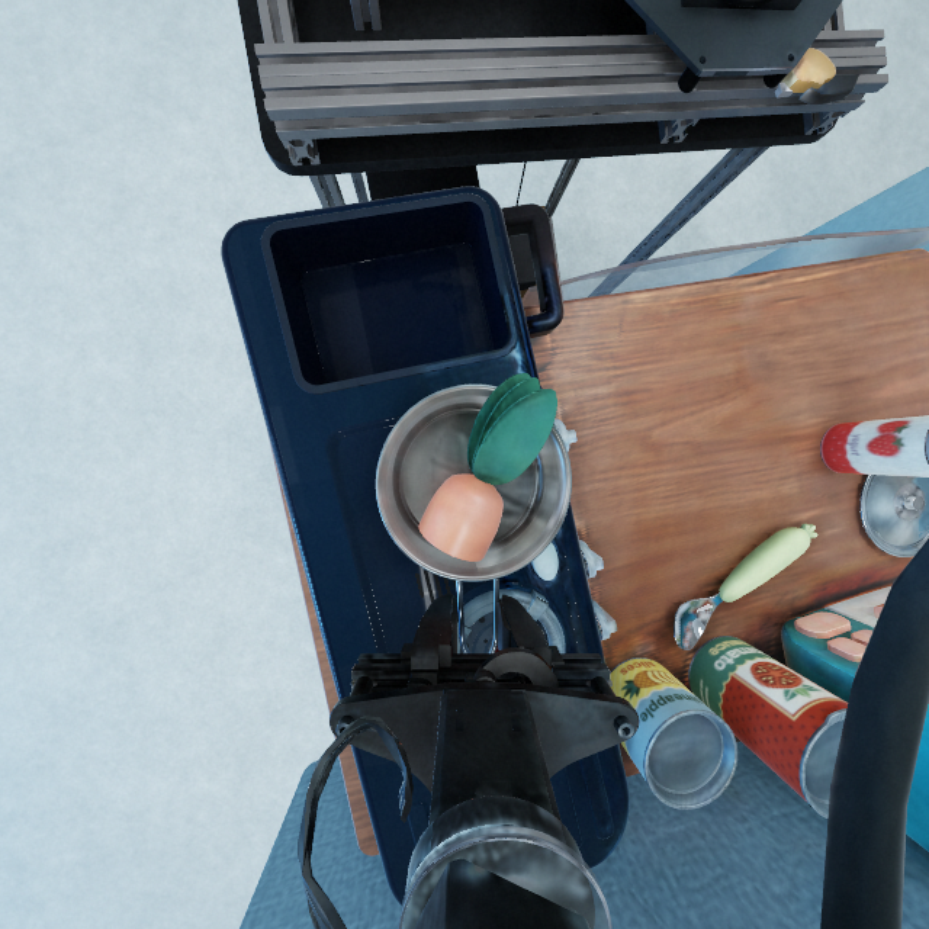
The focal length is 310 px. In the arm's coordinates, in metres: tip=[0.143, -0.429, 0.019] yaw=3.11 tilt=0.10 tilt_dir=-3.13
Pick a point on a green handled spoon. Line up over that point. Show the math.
Green handled spoon: at (781, 542)
Going straight down, the gripper lands at: (469, 589)
Offset right in the picture ≈ 0.261 m
Offset up in the picture ≈ 0.016 m
Picture right, in the arm's axes = (cos(yaw), sin(yaw)) = (cos(3.11), sin(3.11)) = (-1.000, 0.032)
Picture up, in the arm's axes = (-sin(yaw), cos(yaw)) = (-0.032, -1.000)
Move = offset right * picture right + offset up * picture up = 0.261 * (-1.000, 0.032) + 0.016 * (-0.032, -1.000) = (-0.262, -0.008) m
Goal = tip + move = (0.143, -0.429) + (-0.262, -0.008) = (-0.119, -0.437) m
Length of the move = sqrt((-0.262)^2 + (-0.008)^2) = 0.262 m
Lined up already (within 0.02 m)? 0.262 >= 0.02, so no
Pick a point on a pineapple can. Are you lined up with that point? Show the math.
Pineapple can: at (684, 749)
Going straight down, the gripper lands at: (469, 589)
Offset right in the picture ≈ 0.146 m
Offset up in the picture ≈ -0.112 m
Picture right, in the arm's axes = (cos(yaw), sin(yaw)) = (cos(3.11), sin(3.11)) = (-1.000, 0.032)
Picture up, in the arm's axes = (-sin(yaw), cos(yaw)) = (-0.032, -1.000)
Move = offset right * picture right + offset up * picture up = 0.146 * (-1.000, 0.032) + (-0.112) * (-0.032, -1.000) = (-0.142, 0.117) m
Goal = tip + move = (0.143, -0.429) + (-0.142, 0.117) = (0.001, -0.312) m
Length of the move = sqrt((-0.142)^2 + 0.117^2) = 0.184 m
Lined up (within 0.02 m)? 0.184 >= 0.02, so no
